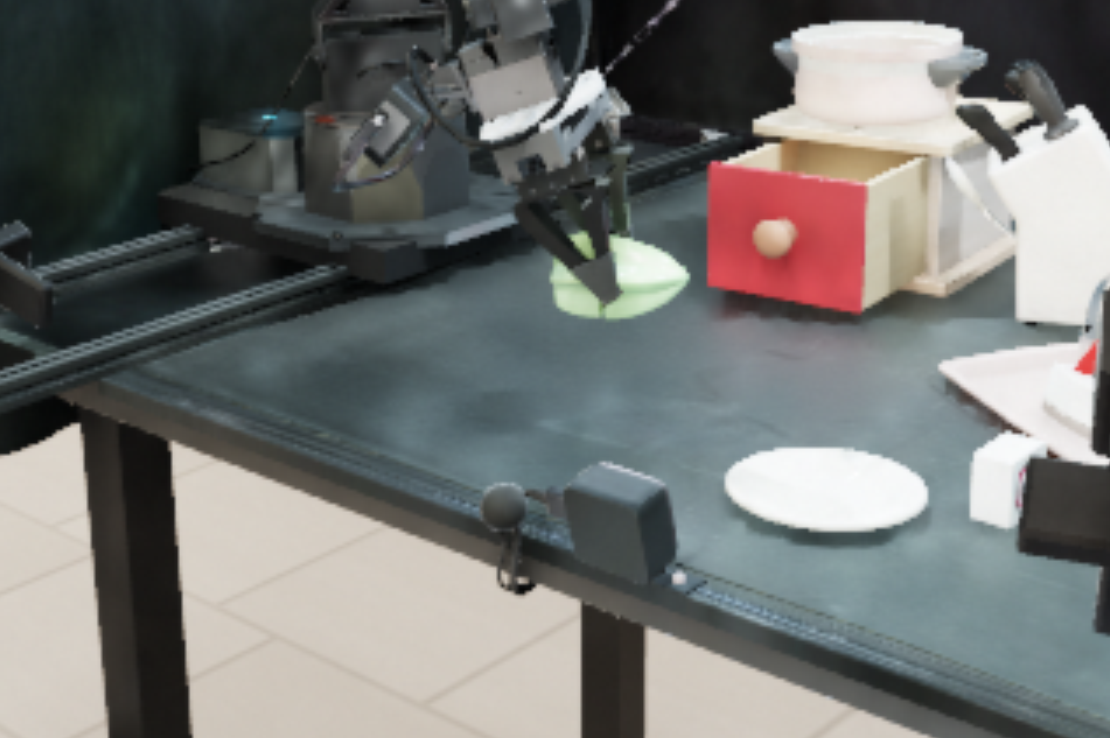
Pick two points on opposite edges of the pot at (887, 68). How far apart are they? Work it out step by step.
True span ≈ 11.7 cm
Edges: (794, 73), (969, 73)
Apparent span = 969 − 794 = 175 px
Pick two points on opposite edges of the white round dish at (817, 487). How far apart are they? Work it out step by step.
True span ≈ 10.1 cm
Edges: (724, 489), (924, 489)
Apparent span = 924 − 724 = 200 px
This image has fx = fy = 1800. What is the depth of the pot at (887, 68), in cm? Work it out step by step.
Distance = focal length × true span / apparent span = 1800 × 11.7 / 175 = 120.3 cm
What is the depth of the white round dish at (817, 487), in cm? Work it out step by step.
Distance = focal length × true span / apparent span = 1800 × 10.1 / 200 = 90.9 cm
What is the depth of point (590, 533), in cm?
86.6
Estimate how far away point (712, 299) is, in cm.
126.2
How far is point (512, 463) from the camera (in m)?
1.003
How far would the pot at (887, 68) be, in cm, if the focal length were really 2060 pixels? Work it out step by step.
Distance = focal length × true span / apparent span = 2060 × 11.7 / 175 = 137.7 cm
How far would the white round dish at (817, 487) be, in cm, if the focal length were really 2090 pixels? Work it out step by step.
Distance = focal length × true span / apparent span = 2090 × 10.1 / 200 = 105.5 cm
